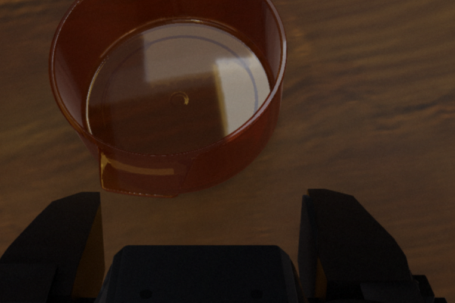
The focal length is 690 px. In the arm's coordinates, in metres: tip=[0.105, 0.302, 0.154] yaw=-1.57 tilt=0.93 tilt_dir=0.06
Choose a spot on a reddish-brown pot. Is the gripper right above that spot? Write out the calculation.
Reddish-brown pot: pixel (199, 84)
Where the gripper would land: (218, 283)
Gap right in the image ≈ -0.006 m
Gap up in the image ≈ 0.079 m
Image right, in the arm's axes = (cos(yaw), sin(yaw)) = (cos(-1.57), sin(-1.57)) = (0.001, -1.000)
Image up, in the arm's axes = (-sin(yaw), cos(yaw)) = (1.000, 0.001)
Move = gap right × image right + gap up × image up = -0.006 × (0.001, -1.000) + 0.079 × (1.000, 0.001) = (0.079, 0.006) m
Goal = tip + move = (0.105, 0.302) + (0.079, 0.006) = (0.184, 0.308) m
Length of the move = √(0.079² + 0.006²) = 0.079 m
Lined up (within 0.02 m)? 0.079 ≥ 0.02, so no
